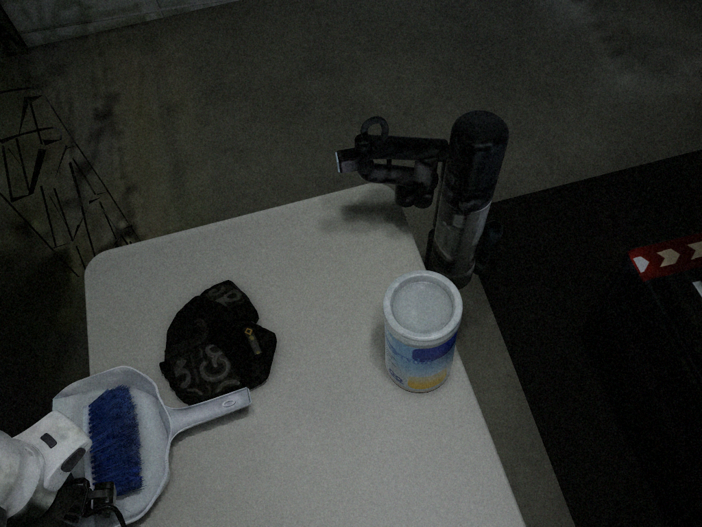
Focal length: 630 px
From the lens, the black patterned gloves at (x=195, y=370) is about 3.4 feet away.
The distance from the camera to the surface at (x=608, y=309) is 5.6 feet.
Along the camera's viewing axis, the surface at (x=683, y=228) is 7.0 feet out.
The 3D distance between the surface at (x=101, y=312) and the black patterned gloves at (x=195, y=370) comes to 0.8 feet.
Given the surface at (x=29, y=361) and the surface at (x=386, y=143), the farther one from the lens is the surface at (x=29, y=361).
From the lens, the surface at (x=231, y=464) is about 3.2 feet away.
